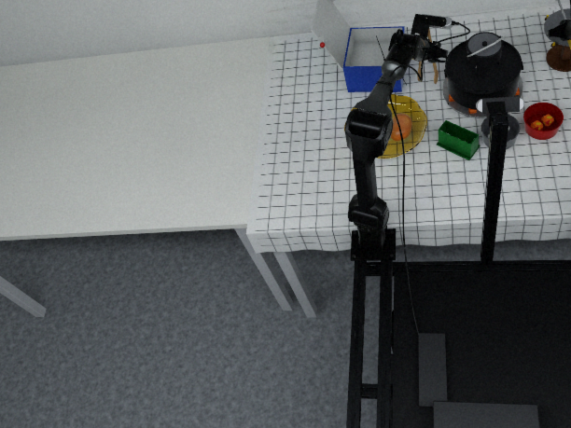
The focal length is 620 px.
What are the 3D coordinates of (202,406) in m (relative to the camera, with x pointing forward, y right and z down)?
(2.381, -0.311, 0.724)

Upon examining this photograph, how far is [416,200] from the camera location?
69.32 inches

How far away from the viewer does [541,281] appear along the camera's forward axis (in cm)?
159.6

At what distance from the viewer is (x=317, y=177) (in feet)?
6.17

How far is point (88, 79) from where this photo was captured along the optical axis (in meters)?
2.34

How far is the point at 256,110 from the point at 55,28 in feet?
2.85

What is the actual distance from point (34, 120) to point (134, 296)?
2.772 ft

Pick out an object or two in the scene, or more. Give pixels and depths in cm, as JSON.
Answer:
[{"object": "red bowl", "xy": [550, 109], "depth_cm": 178.4}, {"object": "holder", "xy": [448, 138], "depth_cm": 178.9}]

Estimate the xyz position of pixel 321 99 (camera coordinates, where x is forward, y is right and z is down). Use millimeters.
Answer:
(2037, 118, -376)

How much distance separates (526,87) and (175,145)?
3.705 feet

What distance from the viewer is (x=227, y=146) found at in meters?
2.02

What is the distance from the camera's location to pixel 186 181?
1987 mm

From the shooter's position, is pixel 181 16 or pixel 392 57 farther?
pixel 181 16

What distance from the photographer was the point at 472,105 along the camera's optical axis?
6.040 feet

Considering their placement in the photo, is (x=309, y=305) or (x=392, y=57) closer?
(x=392, y=57)

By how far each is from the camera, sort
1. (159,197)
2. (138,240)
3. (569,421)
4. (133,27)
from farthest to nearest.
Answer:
(138,240), (133,27), (159,197), (569,421)

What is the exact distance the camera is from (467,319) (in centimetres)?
158.9

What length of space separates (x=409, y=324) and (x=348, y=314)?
2.712ft
